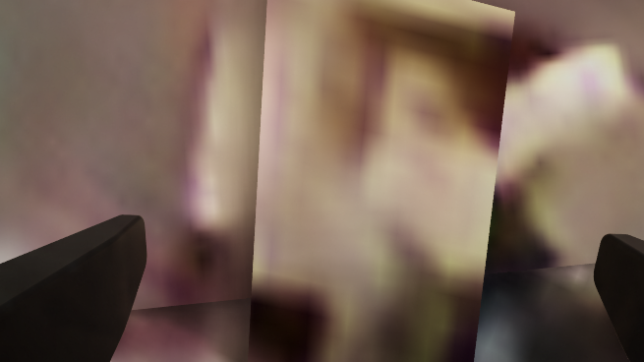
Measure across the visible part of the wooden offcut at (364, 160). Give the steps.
Actual size: about 5.9 cm
Edge pixels: (258, 155), (496, 168)
Size in the image = sqrt((496 - 258)^2 + (168 - 155)^2) = 238 px
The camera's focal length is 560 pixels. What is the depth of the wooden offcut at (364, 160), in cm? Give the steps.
Depth = focal length * actual size / size in the image = 560 * 5.9 / 238 = 13.9 cm
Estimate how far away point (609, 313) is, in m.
0.102
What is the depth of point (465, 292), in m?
0.135
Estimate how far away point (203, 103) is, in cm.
15.7
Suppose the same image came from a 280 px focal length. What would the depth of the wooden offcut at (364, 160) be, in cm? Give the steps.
Depth = focal length * actual size / size in the image = 280 * 5.9 / 238 = 6.9 cm
